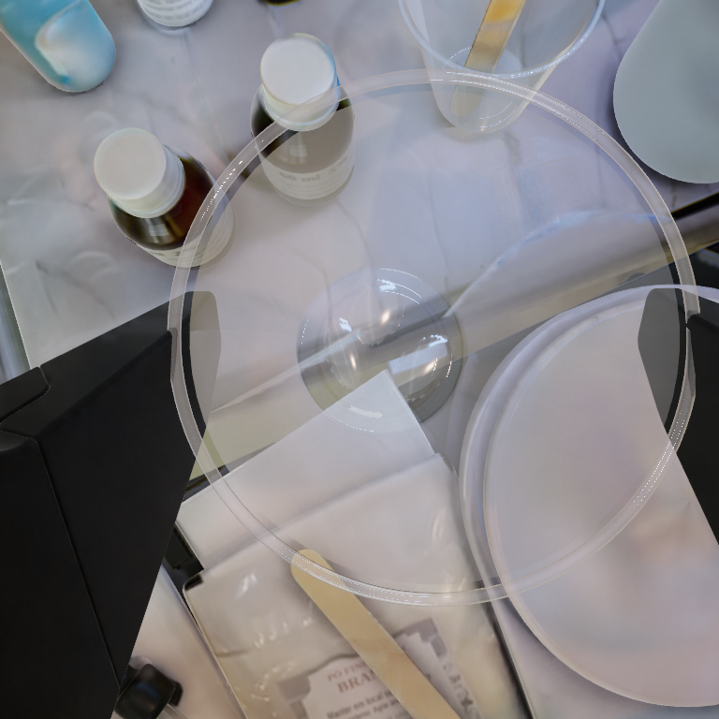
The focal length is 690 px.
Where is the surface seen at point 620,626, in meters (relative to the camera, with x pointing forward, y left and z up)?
(0.246, -0.094, -0.096)

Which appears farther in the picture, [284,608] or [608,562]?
[284,608]

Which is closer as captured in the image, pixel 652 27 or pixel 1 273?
pixel 652 27

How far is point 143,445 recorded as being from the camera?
0.08 metres

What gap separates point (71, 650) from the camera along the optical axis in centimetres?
7.0

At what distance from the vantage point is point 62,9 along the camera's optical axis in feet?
0.94

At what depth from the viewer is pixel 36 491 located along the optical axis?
0.06 meters

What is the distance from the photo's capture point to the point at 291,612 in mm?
267

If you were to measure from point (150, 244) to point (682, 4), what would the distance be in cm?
21.2

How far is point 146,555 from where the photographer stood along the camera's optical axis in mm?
86

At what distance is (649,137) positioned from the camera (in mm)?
292

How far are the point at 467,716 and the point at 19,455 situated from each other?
251mm

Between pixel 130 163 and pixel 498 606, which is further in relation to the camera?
pixel 498 606

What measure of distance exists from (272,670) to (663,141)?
0.27 meters

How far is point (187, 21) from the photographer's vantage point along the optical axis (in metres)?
0.33

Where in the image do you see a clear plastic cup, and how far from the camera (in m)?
[364, 361], 0.180 m

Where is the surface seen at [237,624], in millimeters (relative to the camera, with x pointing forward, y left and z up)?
(270, 48, -104)

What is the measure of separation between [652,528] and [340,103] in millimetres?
196
